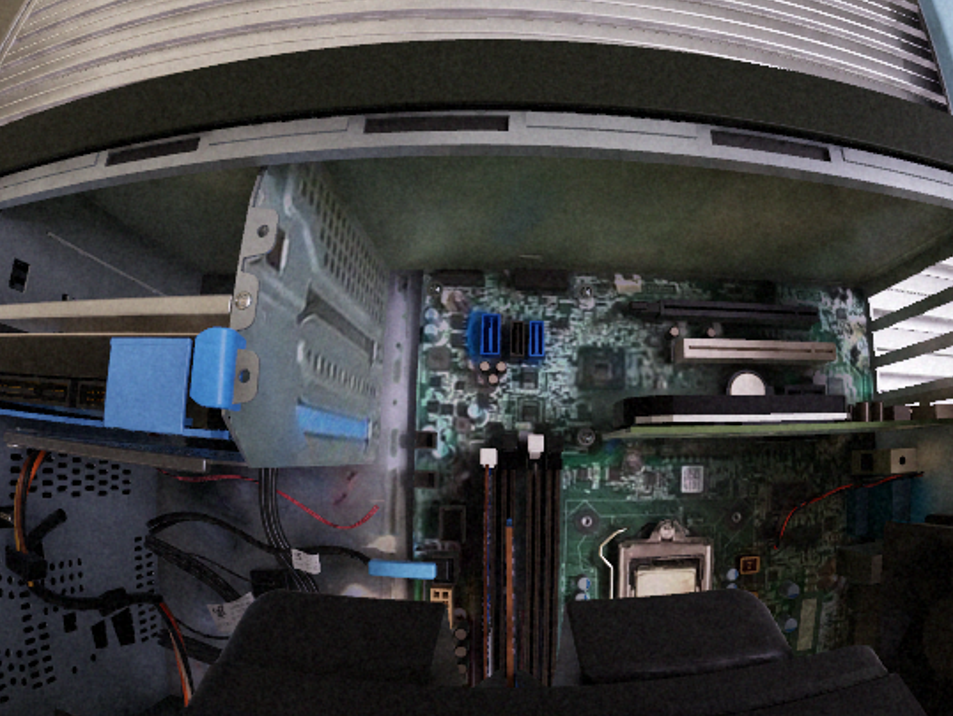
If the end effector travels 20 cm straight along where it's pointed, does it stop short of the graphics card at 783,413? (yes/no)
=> No
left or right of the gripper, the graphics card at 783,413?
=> Right
